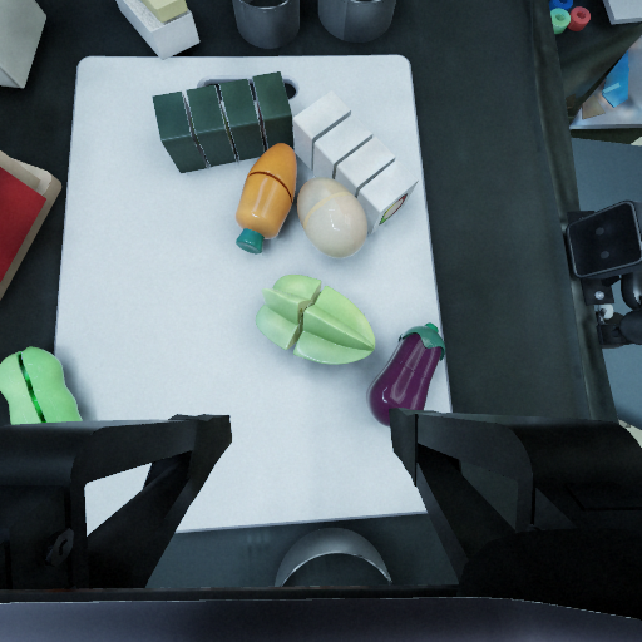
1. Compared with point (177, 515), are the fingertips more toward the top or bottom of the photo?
top
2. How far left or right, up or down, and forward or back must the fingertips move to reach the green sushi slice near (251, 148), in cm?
4.7 centimetres to the left, 15.2 centimetres up and 13.6 centimetres forward
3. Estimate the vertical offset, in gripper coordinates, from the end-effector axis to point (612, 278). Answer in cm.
5.5 centimetres up
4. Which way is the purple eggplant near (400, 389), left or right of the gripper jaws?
right
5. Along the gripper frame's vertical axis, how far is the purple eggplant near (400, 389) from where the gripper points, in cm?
1.1 centimetres down
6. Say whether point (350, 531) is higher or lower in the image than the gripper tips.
lower
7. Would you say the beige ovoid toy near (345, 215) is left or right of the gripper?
right
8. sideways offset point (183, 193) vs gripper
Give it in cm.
10.0 centimetres to the left
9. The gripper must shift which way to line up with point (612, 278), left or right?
right
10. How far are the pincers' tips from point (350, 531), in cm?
roughly 13.7 centimetres
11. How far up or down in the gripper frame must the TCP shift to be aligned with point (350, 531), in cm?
11.3 centimetres down
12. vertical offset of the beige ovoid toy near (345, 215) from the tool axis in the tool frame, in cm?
9.6 centimetres up
